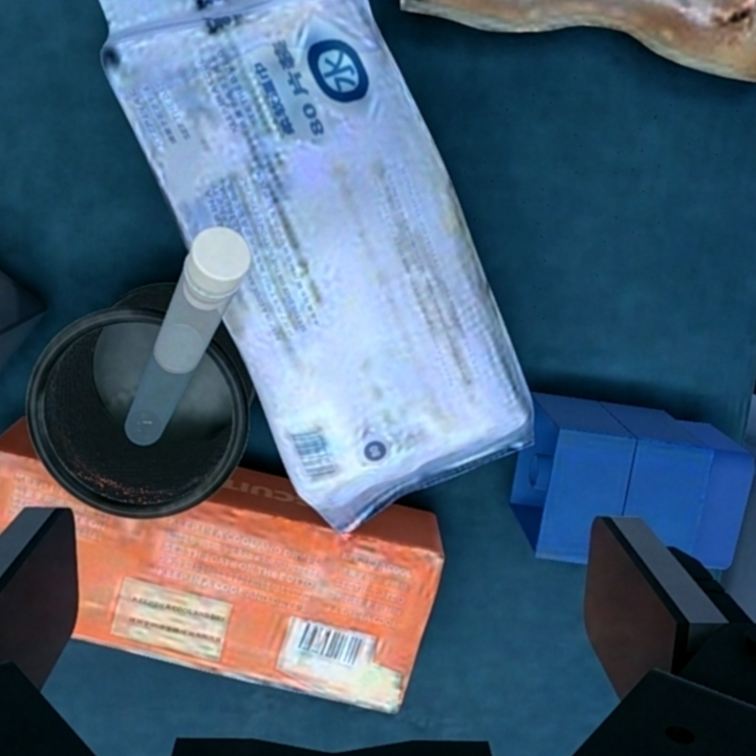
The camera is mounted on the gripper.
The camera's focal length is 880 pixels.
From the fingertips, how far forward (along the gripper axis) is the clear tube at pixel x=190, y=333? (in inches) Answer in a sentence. The approach depth from the fingertips to the clear tube at pixel x=190, y=333 is about 6.5 inches.
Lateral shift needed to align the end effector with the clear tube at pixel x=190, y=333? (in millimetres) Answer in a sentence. Centering the tool tip on the clear tube at pixel x=190, y=333 calls for a sideways translation of 51 millimetres to the left.
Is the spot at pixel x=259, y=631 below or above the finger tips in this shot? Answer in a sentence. In the shot, the spot at pixel x=259, y=631 is below the finger tips.
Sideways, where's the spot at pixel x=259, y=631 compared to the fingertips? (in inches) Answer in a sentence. Measured sideways from the fingers, the position of the spot at pixel x=259, y=631 is 1.5 inches to the left.
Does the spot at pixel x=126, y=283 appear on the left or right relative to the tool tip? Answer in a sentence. Measured against the claw, the spot at pixel x=126, y=283 lies left.
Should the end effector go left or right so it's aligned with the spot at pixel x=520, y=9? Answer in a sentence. Compared with the jaws, the spot at pixel x=520, y=9 is off to the right.
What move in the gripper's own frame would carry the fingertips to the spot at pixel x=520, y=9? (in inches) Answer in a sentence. Shift 3.3 inches to the right, 5.1 inches up and 11.3 inches forward.
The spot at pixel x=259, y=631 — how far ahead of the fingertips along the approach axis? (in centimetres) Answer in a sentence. The forward offset of the spot at pixel x=259, y=631 from the gripper's fingertips along the approach axis is 24.5 centimetres.
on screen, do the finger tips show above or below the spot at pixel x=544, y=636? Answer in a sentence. In the camera image, the finger tips are above the spot at pixel x=544, y=636.
